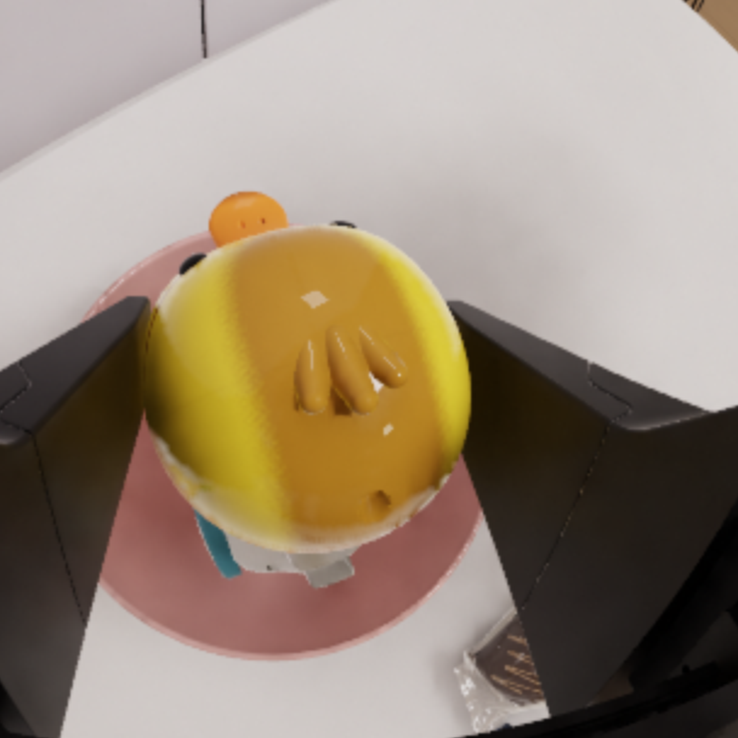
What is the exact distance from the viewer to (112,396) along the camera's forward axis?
7.9cm

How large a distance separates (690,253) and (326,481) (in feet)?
1.128

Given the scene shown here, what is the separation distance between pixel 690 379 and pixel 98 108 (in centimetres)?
36.2

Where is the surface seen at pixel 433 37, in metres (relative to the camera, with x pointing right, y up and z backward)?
(0.047, 0.204, -0.340)

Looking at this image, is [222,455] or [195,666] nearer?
[222,455]

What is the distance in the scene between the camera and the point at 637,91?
1.201 feet

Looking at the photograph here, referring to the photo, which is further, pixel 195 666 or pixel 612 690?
pixel 195 666

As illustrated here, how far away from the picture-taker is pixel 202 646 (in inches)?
6.66

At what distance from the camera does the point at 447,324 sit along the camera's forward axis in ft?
0.270

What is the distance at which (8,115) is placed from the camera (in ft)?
0.771

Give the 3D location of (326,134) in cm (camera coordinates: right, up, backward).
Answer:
(-2.1, 12.4, -30.5)

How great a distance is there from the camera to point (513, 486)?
88 millimetres

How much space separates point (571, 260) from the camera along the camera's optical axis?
1.040 feet

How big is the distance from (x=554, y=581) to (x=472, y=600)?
0.662 ft

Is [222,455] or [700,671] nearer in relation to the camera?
[700,671]

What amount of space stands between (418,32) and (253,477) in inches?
13.78

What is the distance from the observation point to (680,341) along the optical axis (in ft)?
1.049
